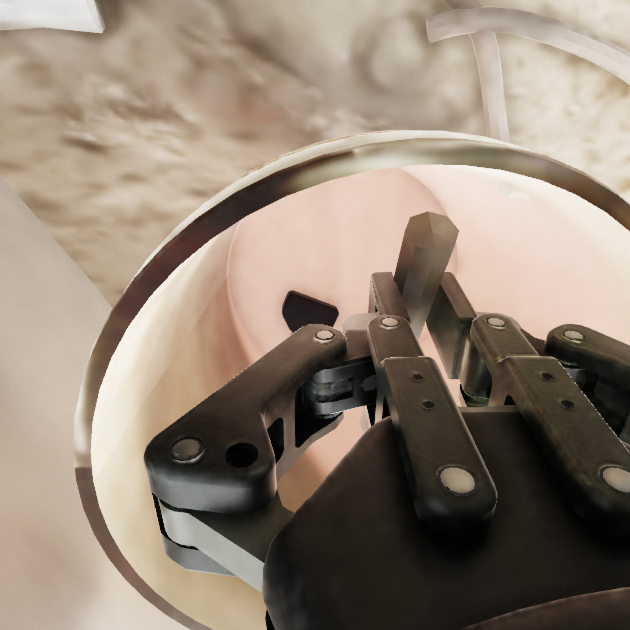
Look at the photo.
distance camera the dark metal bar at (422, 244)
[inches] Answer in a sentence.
The dark metal bar at (422, 244) is at a depth of 5.2 inches.
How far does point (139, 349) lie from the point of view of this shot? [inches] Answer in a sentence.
The distance between the lens and point (139, 349) is 6.2 inches.
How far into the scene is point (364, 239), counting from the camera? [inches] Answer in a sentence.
Point (364, 239) is at a depth of 12.5 inches.
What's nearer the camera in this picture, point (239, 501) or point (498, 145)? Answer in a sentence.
When point (239, 501) and point (498, 145) are compared by distance to the camera, the closer is point (239, 501).
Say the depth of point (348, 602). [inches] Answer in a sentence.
The camera is separated from point (348, 602) by 2.4 inches.
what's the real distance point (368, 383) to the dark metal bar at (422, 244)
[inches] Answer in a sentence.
The actual distance between point (368, 383) and the dark metal bar at (422, 244) is close to 1.7 inches.
